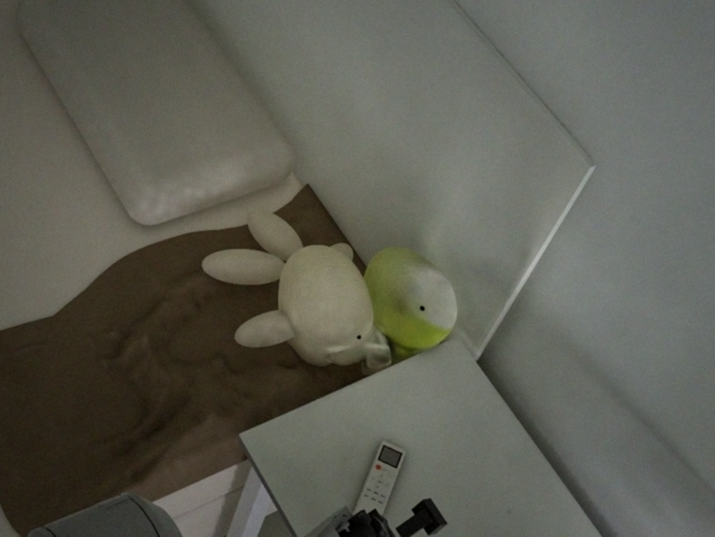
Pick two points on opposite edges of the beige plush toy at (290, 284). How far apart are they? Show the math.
Actual span ≈ 19.6 cm
Opposite edges: (265, 346), (307, 246)
Apparent span = √((307 − 265)² + (346 − 246)²) = 108 px
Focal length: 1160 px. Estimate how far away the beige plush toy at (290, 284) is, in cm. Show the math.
Distance = focal length × actual span / apparent span = 1160 × 19.6 / 108 = 210.5 cm
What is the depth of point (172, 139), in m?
2.332
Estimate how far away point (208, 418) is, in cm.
198.0
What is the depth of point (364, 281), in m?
2.062
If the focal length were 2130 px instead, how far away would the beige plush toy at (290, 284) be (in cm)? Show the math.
Distance = focal length × actual span / apparent span = 2130 × 19.6 / 108 = 386.6 cm
